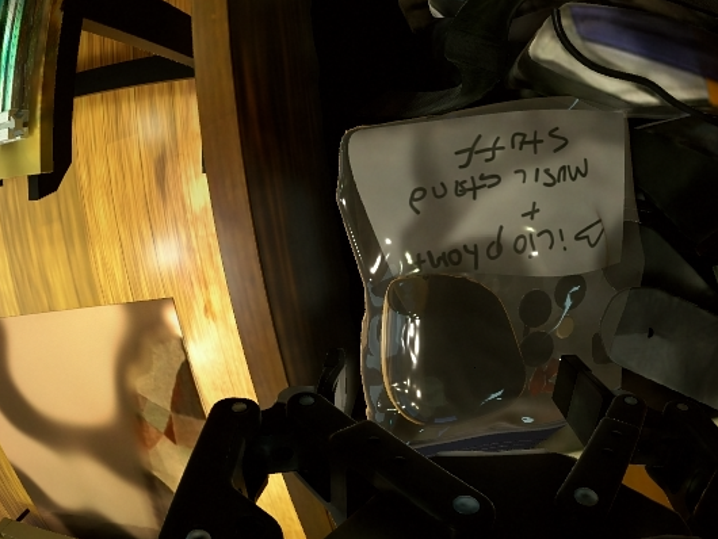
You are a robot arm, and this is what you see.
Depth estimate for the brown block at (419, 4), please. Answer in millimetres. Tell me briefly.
Roughly 208 mm.
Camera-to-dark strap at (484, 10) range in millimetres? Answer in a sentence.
Its depth is about 130 mm.
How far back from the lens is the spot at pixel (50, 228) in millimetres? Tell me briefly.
1255 mm or so.
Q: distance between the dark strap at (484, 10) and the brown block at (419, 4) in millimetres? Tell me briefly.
Around 97 mm.
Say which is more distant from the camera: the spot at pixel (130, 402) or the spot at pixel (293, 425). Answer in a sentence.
I think the spot at pixel (130, 402).
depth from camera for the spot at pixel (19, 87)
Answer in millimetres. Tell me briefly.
Looks like 377 mm.
